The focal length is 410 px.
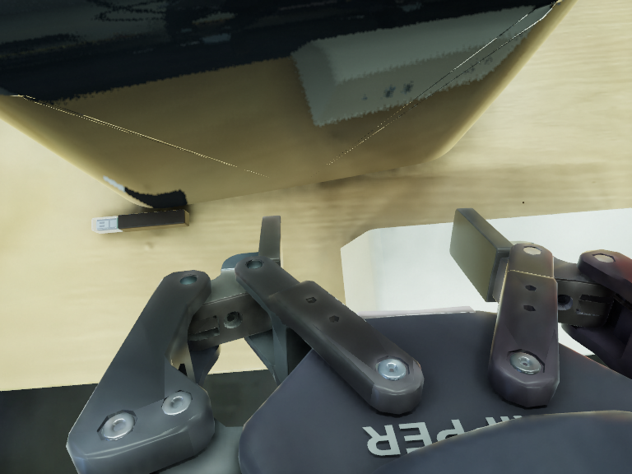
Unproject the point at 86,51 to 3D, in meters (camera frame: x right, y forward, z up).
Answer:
(-0.067, 0.119, 0.054)

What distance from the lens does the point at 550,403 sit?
0.250 feet

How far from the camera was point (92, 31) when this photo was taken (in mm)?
115

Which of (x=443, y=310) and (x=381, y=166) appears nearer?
(x=443, y=310)

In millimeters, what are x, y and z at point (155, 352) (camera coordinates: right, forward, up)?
(-34, 87, -25)

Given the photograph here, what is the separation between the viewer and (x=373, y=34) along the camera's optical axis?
0.433 ft

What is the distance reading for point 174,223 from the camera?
263mm

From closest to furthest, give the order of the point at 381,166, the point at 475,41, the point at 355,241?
the point at 475,41 → the point at 355,241 → the point at 381,166

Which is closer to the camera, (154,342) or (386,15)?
(154,342)

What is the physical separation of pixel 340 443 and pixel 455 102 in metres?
0.168

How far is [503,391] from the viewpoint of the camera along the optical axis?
7.6 cm

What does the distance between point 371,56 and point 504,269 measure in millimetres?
86

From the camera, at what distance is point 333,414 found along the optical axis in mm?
75

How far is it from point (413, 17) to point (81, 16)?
3.83 inches

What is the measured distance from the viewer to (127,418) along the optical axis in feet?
0.236

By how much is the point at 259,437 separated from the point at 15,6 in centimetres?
12.5

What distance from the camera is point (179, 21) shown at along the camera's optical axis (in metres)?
0.117
